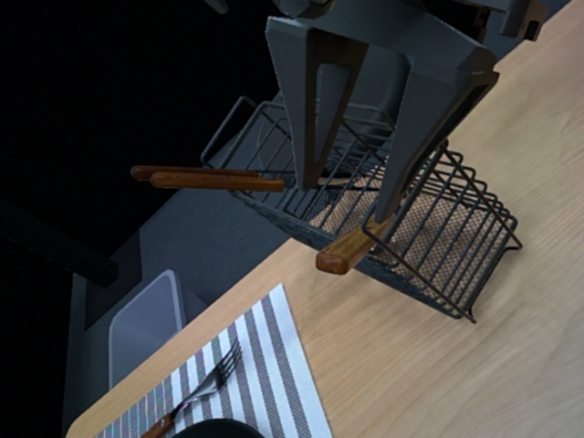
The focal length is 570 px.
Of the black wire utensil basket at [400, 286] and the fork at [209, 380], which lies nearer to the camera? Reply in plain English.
Pretty sure it's the black wire utensil basket.
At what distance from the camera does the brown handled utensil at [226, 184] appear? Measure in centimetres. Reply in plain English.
It's about 42.7 centimeters away.
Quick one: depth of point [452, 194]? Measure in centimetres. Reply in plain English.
About 41.1 centimeters from the camera.
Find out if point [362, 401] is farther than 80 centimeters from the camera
nope
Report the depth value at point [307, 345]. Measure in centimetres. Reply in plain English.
That's 48.5 centimeters.
